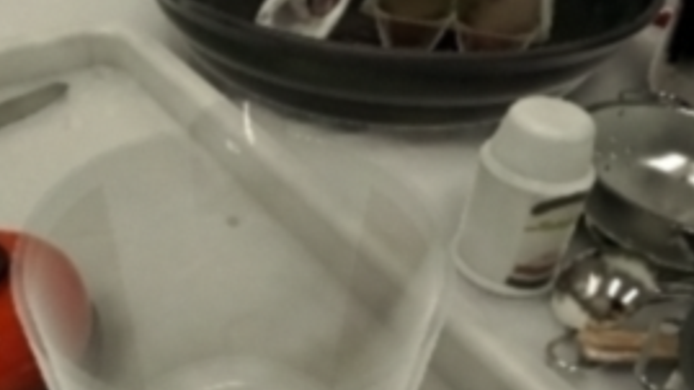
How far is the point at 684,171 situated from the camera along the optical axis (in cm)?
33.9

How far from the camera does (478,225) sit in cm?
27.0

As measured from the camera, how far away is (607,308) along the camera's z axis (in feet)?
0.835

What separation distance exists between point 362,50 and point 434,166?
0.073 meters

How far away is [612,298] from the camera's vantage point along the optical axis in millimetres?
254

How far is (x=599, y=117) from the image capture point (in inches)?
12.95

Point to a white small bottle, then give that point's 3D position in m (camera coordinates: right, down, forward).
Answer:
(512, 210), at (0.056, 0.005, 0.256)

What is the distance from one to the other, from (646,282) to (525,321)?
42 mm

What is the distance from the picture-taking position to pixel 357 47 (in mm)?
309

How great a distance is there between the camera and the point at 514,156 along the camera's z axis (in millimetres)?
251

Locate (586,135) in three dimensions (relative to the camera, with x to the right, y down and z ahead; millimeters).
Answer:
(78, -20, 247)

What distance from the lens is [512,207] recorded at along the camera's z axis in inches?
10.07

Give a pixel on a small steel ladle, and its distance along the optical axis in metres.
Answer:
(602, 298), 0.256 metres

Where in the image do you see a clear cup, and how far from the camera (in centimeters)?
(207,352), 19.5 centimeters

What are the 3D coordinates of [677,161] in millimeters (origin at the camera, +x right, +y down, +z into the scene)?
(146, -16, 341)
